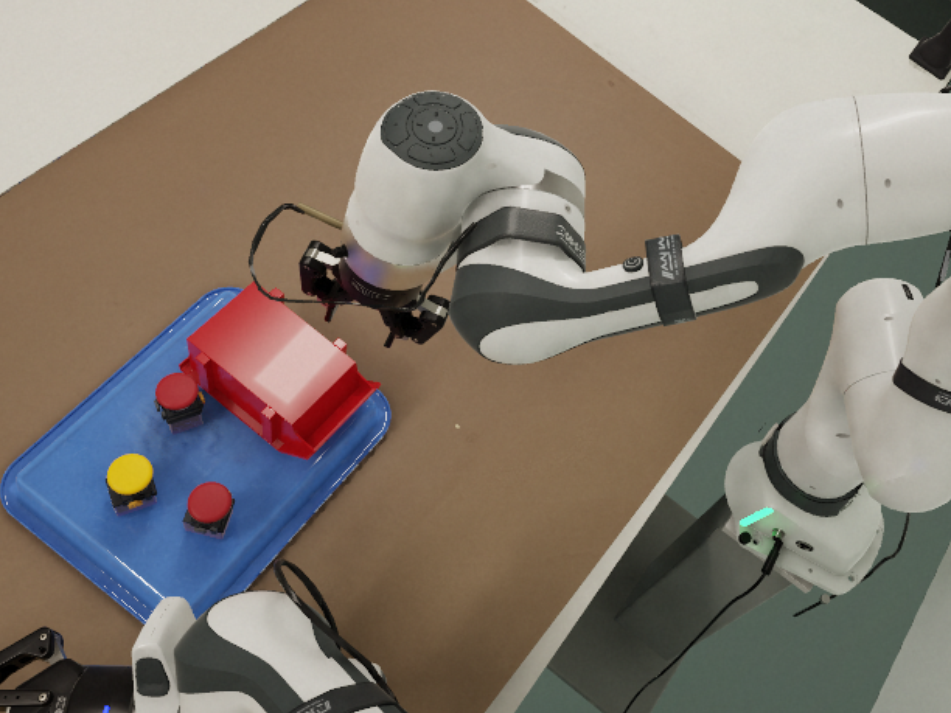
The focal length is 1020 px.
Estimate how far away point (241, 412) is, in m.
1.087
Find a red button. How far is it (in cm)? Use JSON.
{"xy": [205, 518], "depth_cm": 96.5}
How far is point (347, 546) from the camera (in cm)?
108.5
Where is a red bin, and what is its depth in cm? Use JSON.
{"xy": [275, 393], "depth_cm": 103.2}
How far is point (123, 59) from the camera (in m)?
1.308
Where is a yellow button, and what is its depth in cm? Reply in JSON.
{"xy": [126, 485], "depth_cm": 96.2}
